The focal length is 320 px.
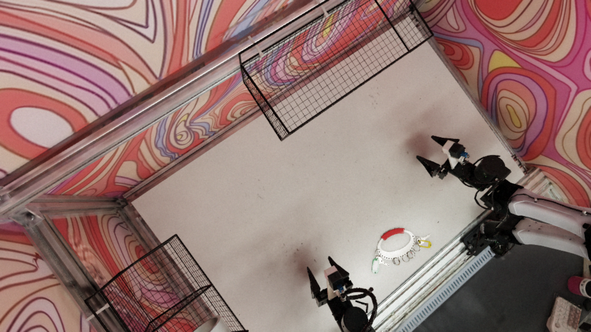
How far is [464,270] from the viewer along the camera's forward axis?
106.6 centimetres

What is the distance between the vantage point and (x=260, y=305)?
0.950m

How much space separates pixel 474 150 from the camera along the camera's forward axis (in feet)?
3.661

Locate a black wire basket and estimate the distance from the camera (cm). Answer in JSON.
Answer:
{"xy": [324, 14], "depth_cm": 58.1}

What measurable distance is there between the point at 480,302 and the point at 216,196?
3.039 ft

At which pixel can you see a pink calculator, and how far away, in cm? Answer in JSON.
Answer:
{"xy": [558, 314], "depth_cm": 109.0}

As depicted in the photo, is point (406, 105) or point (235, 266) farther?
point (406, 105)

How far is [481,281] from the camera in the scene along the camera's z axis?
1074mm

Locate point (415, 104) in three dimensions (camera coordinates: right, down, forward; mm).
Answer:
(410, -210, 1099)

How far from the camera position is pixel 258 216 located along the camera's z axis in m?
0.976

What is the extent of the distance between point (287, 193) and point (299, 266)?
0.224 metres

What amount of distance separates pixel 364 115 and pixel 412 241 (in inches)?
17.33

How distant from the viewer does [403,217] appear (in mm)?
1049

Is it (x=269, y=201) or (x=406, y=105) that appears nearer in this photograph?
(x=269, y=201)

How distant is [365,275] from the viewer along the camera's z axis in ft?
3.310

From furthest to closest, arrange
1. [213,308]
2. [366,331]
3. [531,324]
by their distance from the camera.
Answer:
[531,324] → [213,308] → [366,331]

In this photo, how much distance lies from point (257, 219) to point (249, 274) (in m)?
0.162

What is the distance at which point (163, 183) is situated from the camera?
943mm

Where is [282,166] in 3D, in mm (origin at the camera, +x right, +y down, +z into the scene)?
(-40, 3, 1004)

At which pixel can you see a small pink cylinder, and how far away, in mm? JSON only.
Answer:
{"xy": [584, 286], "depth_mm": 1066}
